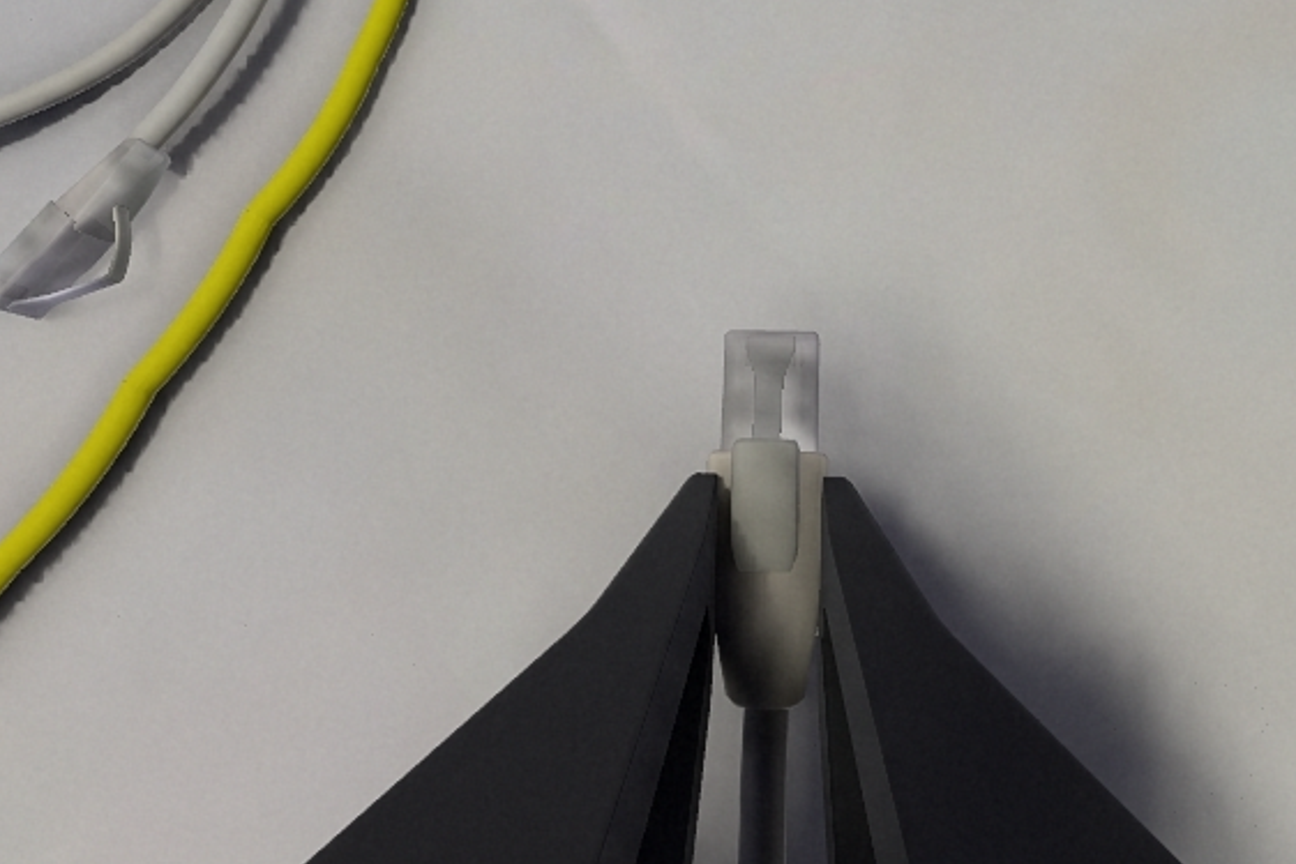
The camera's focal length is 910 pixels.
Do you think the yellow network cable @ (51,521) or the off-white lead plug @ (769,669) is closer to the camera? The off-white lead plug is nearer.
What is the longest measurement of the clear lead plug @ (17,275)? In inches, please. Somewhere around 1.6 inches.
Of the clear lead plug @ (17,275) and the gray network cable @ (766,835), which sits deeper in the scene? The clear lead plug lies farther out.
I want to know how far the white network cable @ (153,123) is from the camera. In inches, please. I'd estimate 6.8 inches.
